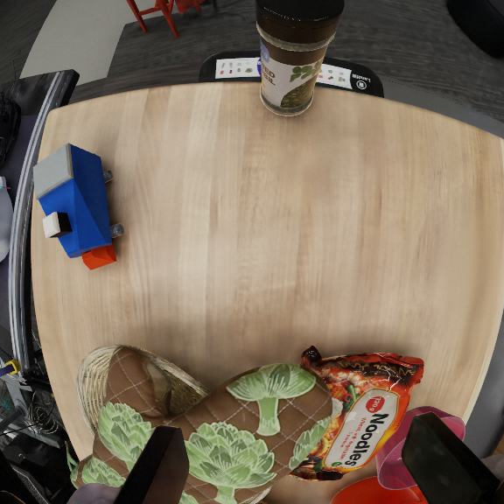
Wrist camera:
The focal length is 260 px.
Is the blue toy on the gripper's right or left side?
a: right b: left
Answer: b
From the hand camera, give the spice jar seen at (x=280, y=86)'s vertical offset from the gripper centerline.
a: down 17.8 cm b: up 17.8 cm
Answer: b
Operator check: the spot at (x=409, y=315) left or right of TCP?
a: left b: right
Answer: b
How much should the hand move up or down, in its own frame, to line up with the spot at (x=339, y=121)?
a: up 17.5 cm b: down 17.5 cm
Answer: a
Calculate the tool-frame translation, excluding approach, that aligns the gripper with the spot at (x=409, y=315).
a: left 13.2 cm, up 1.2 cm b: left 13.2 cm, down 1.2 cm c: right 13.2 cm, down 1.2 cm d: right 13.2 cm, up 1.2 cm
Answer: c
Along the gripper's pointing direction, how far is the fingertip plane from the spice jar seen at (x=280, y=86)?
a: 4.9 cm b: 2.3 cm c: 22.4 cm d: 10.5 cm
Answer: d
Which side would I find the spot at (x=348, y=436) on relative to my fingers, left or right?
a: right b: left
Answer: a
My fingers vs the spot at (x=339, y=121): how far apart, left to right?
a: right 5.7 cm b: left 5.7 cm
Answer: a
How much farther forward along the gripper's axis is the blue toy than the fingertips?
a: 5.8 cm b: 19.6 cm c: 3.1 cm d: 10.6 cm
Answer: d
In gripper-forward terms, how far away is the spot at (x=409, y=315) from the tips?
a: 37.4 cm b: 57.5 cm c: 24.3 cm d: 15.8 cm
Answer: d
